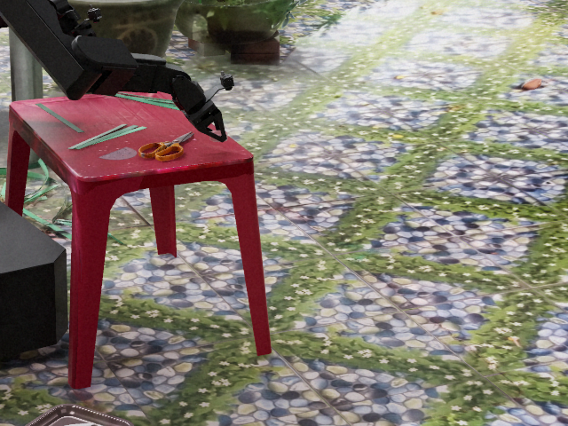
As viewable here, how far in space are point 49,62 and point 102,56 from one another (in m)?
0.111

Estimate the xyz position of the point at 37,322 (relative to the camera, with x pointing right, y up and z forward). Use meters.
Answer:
(-0.571, -0.254, 3.453)

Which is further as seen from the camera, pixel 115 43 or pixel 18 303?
pixel 18 303

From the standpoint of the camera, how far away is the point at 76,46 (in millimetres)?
3072

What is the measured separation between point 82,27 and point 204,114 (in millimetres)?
582

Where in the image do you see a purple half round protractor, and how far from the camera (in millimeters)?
(127, 152), 3426 millimeters

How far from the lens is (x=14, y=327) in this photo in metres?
3.422

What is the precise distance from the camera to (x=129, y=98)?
12.554 feet

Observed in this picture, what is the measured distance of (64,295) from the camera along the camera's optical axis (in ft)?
11.567

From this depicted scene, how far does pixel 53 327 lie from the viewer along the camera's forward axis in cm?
348.3

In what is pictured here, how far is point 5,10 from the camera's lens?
311.8 centimetres

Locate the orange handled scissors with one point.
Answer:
(176, 142)

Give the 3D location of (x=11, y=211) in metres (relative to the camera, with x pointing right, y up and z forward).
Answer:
(-0.680, 0.003, 3.724)

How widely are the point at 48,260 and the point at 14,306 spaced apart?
13.1 cm

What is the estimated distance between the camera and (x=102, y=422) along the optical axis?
3228mm

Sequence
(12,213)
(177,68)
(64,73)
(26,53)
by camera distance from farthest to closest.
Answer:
(26,53) → (12,213) → (177,68) → (64,73)

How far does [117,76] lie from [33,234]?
1.946 feet

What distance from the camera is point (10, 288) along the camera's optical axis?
11.100 feet

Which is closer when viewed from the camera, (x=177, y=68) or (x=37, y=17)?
(x=37, y=17)

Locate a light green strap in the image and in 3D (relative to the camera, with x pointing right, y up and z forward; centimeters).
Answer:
(32, 215), at (-73.6, -0.6, 435.9)
